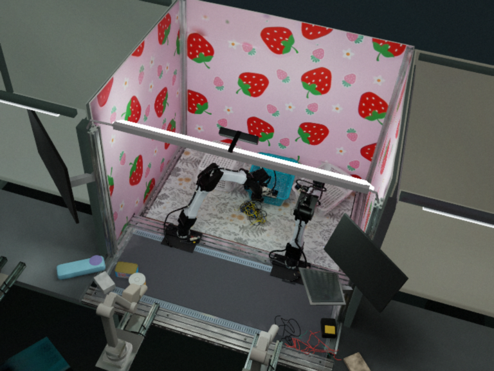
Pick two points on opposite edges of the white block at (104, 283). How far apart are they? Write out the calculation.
Physical span ≈ 10.5 cm
Endpoints: (98, 274), (110, 291)
Span in the image = √((110 - 98)² + (291 - 274)²) = 21 px
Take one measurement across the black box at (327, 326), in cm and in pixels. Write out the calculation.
Physical span ≈ 9.5 cm
Endpoints: (327, 318), (329, 338)
Span in the image = √((329 - 327)² + (338 - 318)²) = 20 px
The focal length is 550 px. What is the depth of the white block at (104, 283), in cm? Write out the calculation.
Depth = focal length × physical span / span in the image = 550 × 10.5 / 21 = 275.0 cm
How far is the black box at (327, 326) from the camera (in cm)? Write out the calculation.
Depth = focal length × physical span / span in the image = 550 × 9.5 / 20 = 261.2 cm
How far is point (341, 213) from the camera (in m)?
3.217
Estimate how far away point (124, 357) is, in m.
2.410
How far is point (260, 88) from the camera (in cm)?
321.0
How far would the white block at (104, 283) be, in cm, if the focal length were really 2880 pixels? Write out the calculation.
Depth = focal length × physical span / span in the image = 2880 × 10.5 / 21 = 1440.0 cm
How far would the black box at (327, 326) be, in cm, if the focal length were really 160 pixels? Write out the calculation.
Depth = focal length × physical span / span in the image = 160 × 9.5 / 20 = 76.0 cm
